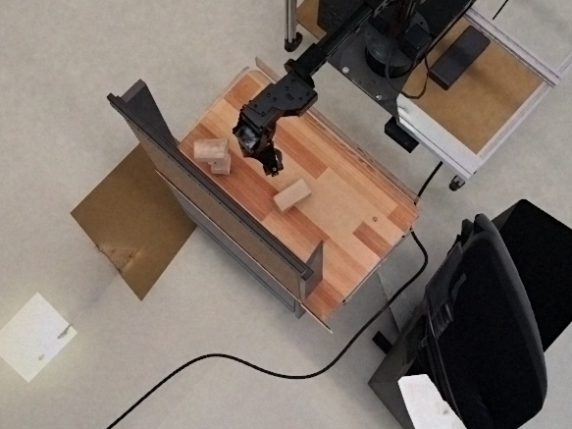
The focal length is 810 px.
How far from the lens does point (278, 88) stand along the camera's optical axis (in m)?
1.017

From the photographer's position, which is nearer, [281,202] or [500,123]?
[281,202]

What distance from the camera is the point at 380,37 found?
4.383 feet

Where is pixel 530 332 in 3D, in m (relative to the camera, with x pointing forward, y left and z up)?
(1.327, -0.389, -0.189)

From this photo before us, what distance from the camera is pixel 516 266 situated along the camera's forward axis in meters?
1.436

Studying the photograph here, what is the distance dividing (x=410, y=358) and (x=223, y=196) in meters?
0.592

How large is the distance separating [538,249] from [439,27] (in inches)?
16.46

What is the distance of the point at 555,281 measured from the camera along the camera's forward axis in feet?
4.695

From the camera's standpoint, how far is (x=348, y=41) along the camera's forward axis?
1.417 meters

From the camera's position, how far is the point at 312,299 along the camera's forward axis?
137.4 centimetres

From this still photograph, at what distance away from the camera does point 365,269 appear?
138.3 centimetres

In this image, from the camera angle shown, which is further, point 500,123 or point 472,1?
point 500,123

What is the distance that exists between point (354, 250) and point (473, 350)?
9.94 inches

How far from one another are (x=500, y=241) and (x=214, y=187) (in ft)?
1.864

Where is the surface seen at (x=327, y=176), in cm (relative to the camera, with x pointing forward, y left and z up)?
(141.3, -7.1, 6.6)

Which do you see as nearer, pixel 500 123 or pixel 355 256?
pixel 355 256

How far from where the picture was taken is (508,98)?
1.820 m

